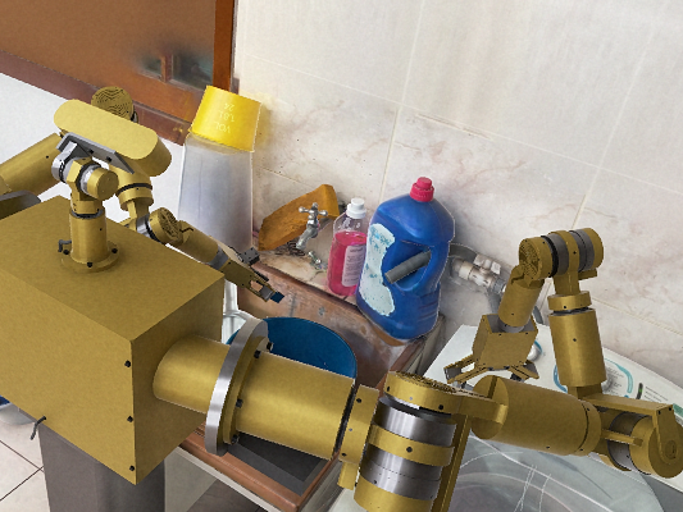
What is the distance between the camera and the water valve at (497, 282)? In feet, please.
4.6
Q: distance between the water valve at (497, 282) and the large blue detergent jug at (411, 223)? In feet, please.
0.8
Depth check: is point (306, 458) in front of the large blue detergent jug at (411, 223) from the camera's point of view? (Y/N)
Y
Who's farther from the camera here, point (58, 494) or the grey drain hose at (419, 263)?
grey drain hose at (419, 263)
